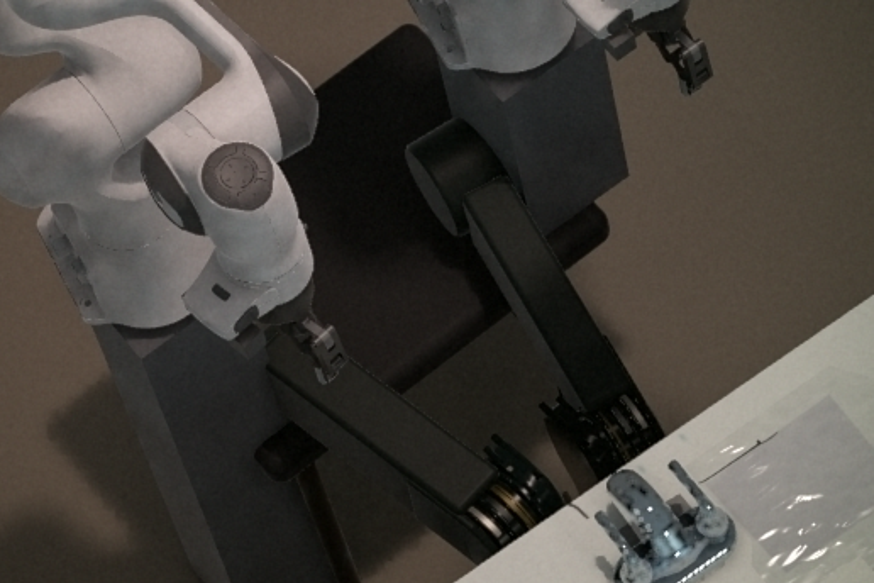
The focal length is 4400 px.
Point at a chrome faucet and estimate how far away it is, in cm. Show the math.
Position in the image: (710, 527)
Endpoints: (616, 472), (692, 582)
Size in the image = √((692 − 616)² + (582 − 472)²) = 134 px
Actual size ≈ 14.0 cm
Distance from the camera = focal length × actual size ÷ size in the image = 4400 × 14.0 ÷ 134 = 459.7 cm
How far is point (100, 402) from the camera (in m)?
5.656
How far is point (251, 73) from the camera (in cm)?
423.2
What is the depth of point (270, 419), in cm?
508.7
